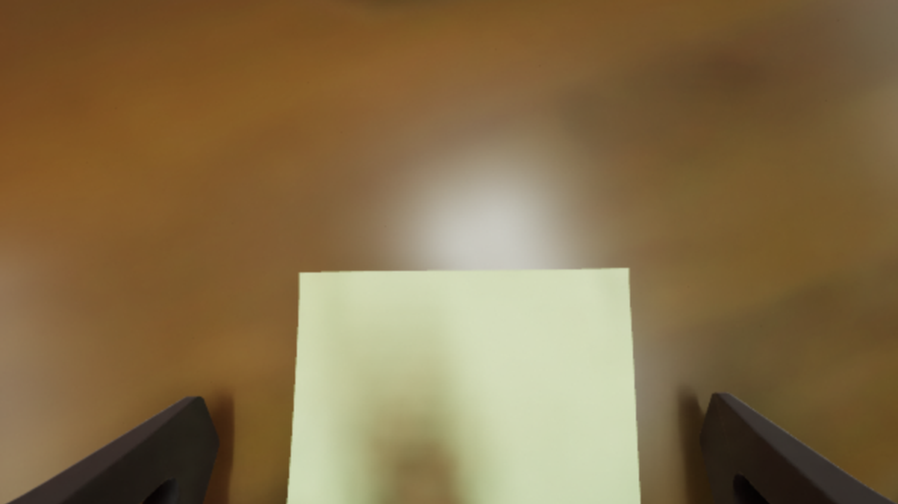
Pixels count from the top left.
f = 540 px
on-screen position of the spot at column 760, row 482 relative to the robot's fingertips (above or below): below
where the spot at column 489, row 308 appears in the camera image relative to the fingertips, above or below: above
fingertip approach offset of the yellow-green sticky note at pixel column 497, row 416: 0.8 centimetres
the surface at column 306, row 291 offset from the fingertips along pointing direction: 2.6 centimetres
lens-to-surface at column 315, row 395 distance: 12.0 centimetres
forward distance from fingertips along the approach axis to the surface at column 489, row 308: 2.3 centimetres
